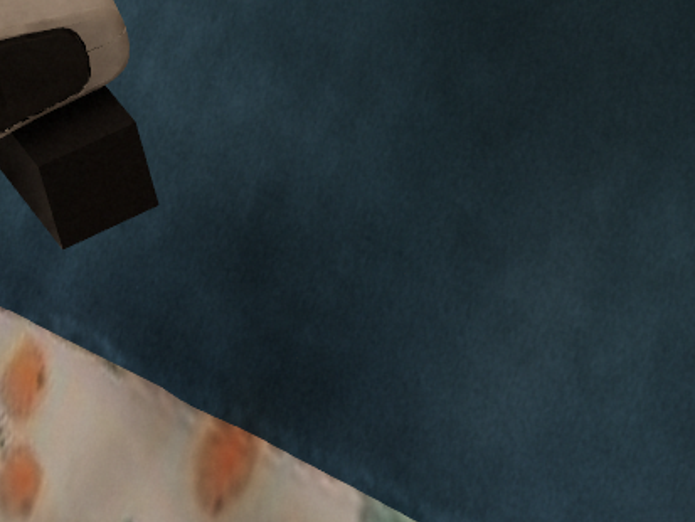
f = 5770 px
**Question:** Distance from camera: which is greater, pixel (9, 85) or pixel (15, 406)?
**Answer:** From the camera's viewpoint, the farther of pixel (9, 85) and pixel (15, 406) is pixel (15, 406).

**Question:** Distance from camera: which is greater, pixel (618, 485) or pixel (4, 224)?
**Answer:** From the camera's viewpoint, the farther of pixel (618, 485) and pixel (4, 224) is pixel (4, 224).

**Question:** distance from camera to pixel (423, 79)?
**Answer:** Relative to the camera, pixel (423, 79) sits at a depth of 1.43 metres.

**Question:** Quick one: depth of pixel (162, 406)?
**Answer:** Seen from the camera, pixel (162, 406) lies at a depth of 1.48 metres.

